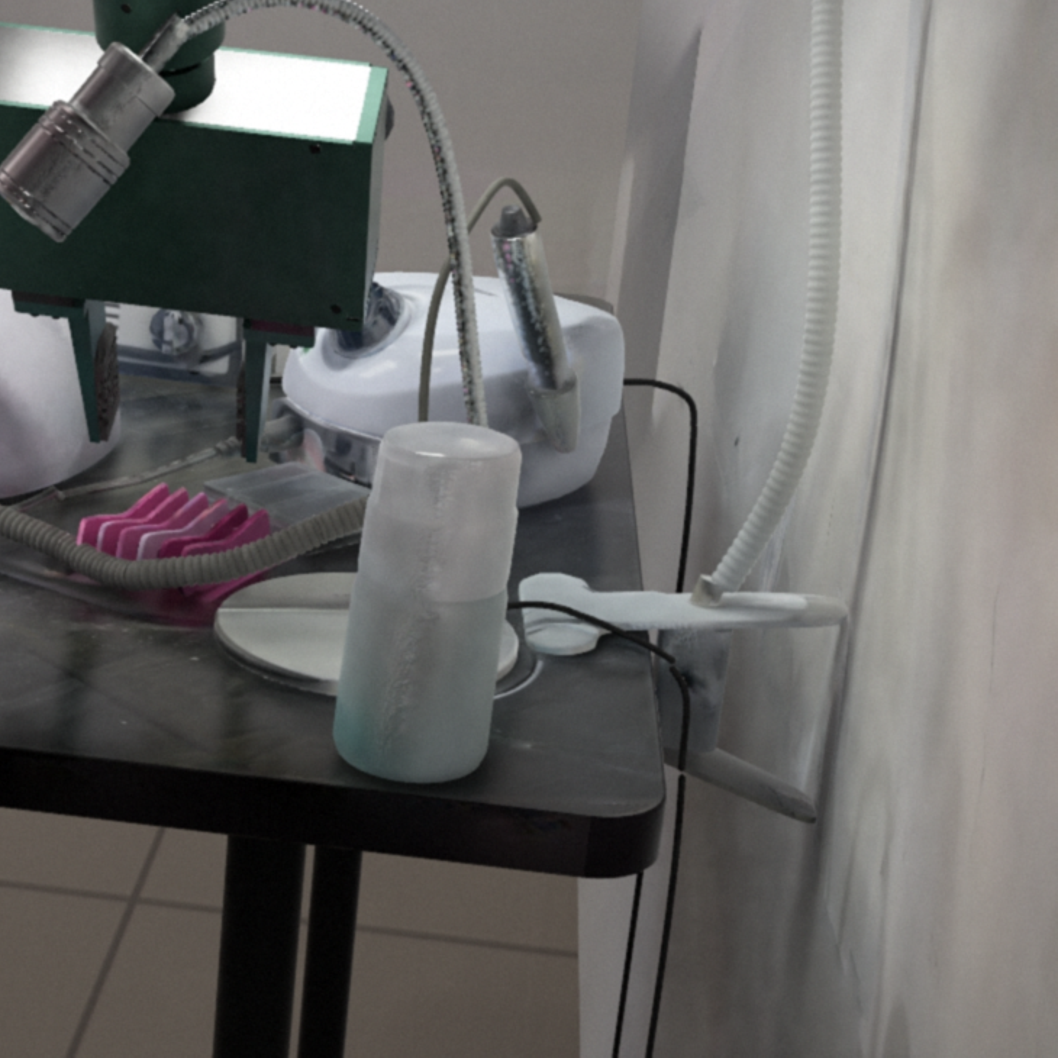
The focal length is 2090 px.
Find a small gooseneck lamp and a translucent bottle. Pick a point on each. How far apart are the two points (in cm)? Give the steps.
Small gooseneck lamp: pixel (94, 119), depth ≈ 63.7 cm
Translucent bottle: pixel (436, 661), depth ≈ 59.6 cm
Offset in the image plane ≈ 19.2 cm
Depth offset = 63.7 − 59.6 = 4.1 cm
Straight-line distance = √(offset in the image plane² + depth offset²) = √(19.2² + 4.1²) = 19.6 cm
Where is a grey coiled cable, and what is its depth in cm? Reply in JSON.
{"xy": [0, 519], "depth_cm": 76.7}
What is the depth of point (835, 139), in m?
0.707
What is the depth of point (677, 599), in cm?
74.8
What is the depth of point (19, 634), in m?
0.700
